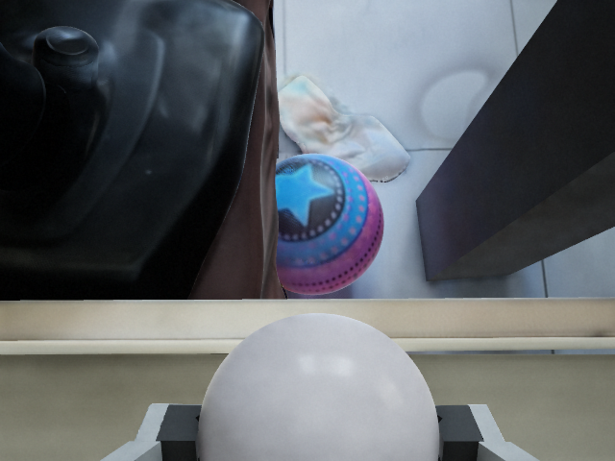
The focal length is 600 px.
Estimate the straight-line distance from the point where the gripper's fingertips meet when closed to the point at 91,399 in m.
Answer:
0.195

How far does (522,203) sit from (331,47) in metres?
0.620

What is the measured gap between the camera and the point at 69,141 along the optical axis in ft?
1.403

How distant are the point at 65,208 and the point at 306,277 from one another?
0.434m

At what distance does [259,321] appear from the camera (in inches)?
8.84

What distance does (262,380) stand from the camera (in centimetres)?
13.2

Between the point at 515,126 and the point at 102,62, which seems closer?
the point at 102,62

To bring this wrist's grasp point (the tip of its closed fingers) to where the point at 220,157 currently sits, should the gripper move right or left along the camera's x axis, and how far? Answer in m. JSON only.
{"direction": "left", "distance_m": 0.072}

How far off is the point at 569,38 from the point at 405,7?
706 millimetres

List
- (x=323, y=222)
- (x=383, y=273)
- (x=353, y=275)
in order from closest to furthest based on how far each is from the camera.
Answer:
(x=323, y=222) → (x=353, y=275) → (x=383, y=273)

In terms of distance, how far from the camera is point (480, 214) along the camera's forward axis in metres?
0.694

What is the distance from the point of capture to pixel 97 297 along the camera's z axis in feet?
1.495

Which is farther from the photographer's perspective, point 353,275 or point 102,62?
point 353,275

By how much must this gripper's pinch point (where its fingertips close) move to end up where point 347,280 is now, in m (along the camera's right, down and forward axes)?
(0.054, 0.020, 0.689)

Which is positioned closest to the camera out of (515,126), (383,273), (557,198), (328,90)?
(557,198)

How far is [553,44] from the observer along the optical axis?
48.5cm

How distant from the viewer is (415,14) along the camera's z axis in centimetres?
110.9

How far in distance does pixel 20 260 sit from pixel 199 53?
224mm

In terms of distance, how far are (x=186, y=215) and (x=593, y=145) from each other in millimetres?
307

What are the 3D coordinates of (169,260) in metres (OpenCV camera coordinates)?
(-0.107, 0.023, 0.463)

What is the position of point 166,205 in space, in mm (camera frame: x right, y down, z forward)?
(-107, -19, 453)

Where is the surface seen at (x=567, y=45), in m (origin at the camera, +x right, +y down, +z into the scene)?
(0.202, -0.143, 0.464)

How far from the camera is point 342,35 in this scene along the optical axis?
1094mm

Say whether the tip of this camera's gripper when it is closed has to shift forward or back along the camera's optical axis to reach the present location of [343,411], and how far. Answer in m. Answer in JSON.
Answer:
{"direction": "back", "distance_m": 0.035}

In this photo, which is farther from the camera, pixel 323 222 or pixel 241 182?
pixel 323 222

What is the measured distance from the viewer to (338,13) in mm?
1104

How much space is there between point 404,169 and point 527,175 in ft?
1.573
